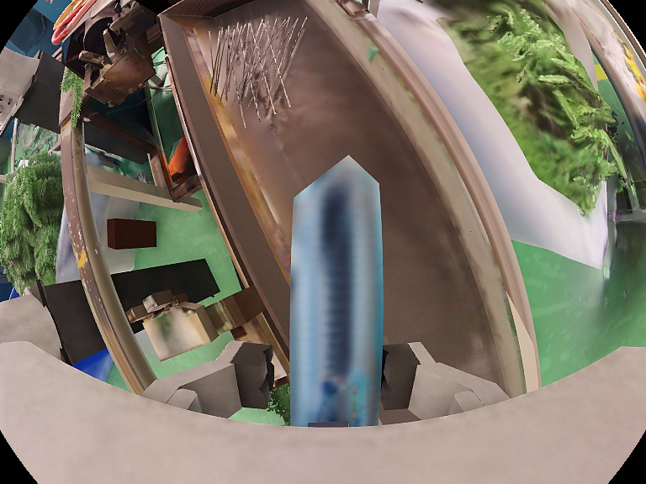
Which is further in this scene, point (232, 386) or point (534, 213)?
point (534, 213)

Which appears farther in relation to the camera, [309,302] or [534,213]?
[534,213]

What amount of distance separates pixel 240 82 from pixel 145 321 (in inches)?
10.10

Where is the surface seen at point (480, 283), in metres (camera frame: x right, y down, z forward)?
(0.128, 0.034, 0.180)

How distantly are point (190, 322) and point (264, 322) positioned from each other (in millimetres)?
80

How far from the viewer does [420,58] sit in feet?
1.335

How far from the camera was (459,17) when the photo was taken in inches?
13.92

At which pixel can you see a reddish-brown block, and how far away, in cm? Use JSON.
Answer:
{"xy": [135, 228], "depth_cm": 78.0}

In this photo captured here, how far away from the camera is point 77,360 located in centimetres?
25.5

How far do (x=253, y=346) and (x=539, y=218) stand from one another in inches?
27.00

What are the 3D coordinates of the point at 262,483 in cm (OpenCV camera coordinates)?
(-0.8, 3.1, 2.2)

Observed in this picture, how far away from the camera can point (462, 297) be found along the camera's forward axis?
0.650ft

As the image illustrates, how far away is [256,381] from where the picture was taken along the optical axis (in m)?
0.067

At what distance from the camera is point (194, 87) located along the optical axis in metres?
0.177

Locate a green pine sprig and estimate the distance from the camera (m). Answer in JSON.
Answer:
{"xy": [33, 213], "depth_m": 0.387}

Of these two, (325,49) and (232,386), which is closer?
(232,386)

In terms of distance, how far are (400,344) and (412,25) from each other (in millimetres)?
568

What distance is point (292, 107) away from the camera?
0.201 m

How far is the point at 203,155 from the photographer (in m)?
0.156
